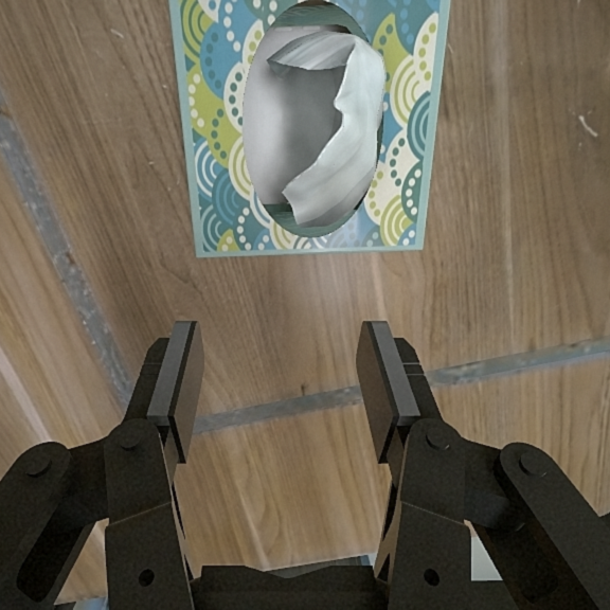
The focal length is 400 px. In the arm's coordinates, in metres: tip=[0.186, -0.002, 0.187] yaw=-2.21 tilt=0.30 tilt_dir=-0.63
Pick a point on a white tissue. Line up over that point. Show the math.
White tissue: pixel (354, 169)
Where the gripper would land: (276, 226)
Gap right in the picture ≈ 0.031 m
Gap up in the picture ≈ 0.050 m
Picture right, in the arm's axes = (cos(yaw), sin(yaw)) = (cos(-2.21), sin(-2.21)) = (-0.597, -0.803)
Picture up, in the arm's axes = (-sin(yaw), cos(yaw)) = (0.803, -0.597)
Move = gap right × picture right + gap up × picture up = 0.031 × (-0.597, -0.803) + 0.050 × (0.803, -0.597) = (0.022, -0.055) m
Target = tip + move = (0.186, -0.002) + (0.022, -0.055) = (0.208, -0.057) m
Length of the move = √(0.022² + (-0.055)²) = 0.059 m
Lined up to begin with (within 0.02 m)? 0.059 ≥ 0.02, so no
